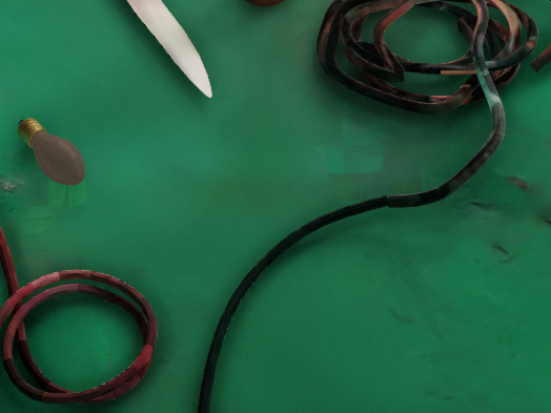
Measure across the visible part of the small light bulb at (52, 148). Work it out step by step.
Real size ≈ 1.8 cm
Endpoints: (38, 164), (63, 138)
Size in the image = √((63 − 38)² + (164 − 138)²) = 36 px
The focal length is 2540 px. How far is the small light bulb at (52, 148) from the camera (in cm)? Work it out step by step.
Depth = focal length × real size / size in the image = 2540 × 1.8 / 36 = 127.0 cm
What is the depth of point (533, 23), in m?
1.329
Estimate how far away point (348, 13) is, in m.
1.332
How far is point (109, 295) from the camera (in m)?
1.210
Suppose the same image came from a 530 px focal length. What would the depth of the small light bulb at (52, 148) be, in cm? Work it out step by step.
Depth = focal length × real size / size in the image = 530 × 1.8 / 36 = 26.5 cm
